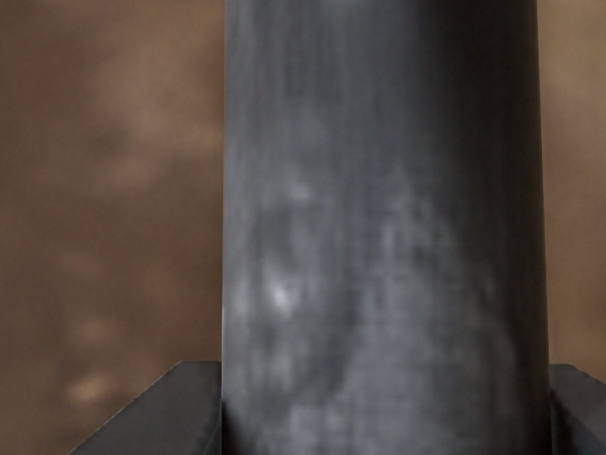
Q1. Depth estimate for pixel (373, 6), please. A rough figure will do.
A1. Approx. 4 inches

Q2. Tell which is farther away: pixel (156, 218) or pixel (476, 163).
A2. Pixel (156, 218)

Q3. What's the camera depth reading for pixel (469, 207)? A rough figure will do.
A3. Approx. 4 inches

